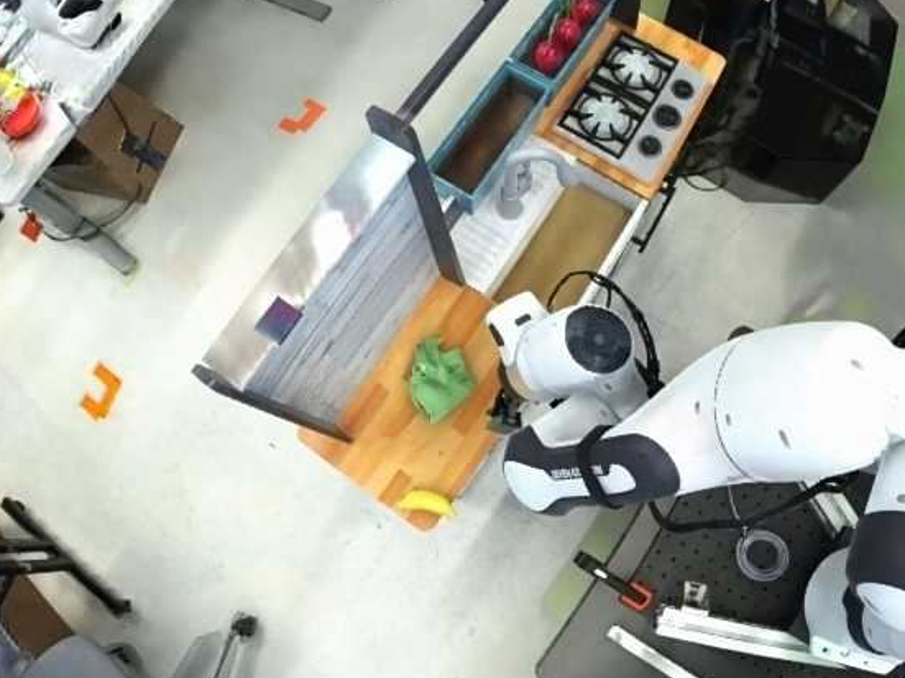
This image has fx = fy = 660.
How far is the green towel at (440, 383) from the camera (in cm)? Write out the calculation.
True size ≈ 12.1 cm
Edge pixels: (421, 343), (452, 408)
Size in the image = √((452 - 421)² + (408 - 343)²) = 72 px
Distance from the camera = focal length × true size / size in the image = 660 × 12.1 / 72 = 110.9 cm
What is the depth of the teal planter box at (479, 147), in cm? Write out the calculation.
True size ≈ 27.3 cm
Edge pixels: (443, 198), (533, 72)
Size in the image = √((533 - 443)² + (198 - 72)²) = 155 px
Distance from the camera = focal length × true size / size in the image = 660 × 27.3 / 155 = 116.2 cm
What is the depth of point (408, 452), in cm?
108.2
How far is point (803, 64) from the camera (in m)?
1.464
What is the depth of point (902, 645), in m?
0.471
